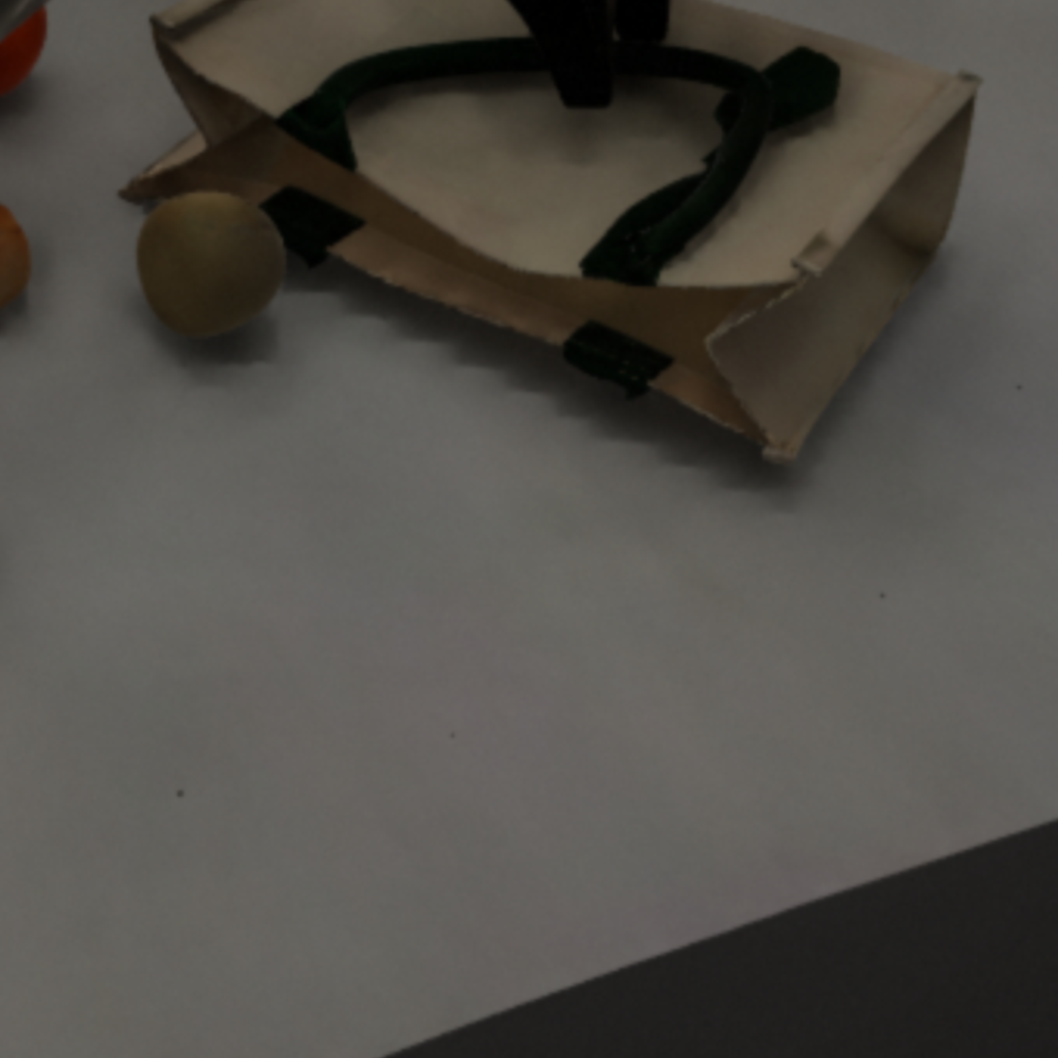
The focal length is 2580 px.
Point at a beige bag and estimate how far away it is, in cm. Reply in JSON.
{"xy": [636, 219], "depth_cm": 104.8}
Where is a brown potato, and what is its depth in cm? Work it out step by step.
Location: (222, 275)
Endpoints: (137, 264), (286, 264)
Span in the image = 286 - 137 = 149 px
Physical span: about 6.0 cm
Depth = focal length * physical span / span in the image = 2580 * 6.0 / 149 = 103.9 cm
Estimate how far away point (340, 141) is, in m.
1.05
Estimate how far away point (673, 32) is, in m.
1.19
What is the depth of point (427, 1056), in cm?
78.6
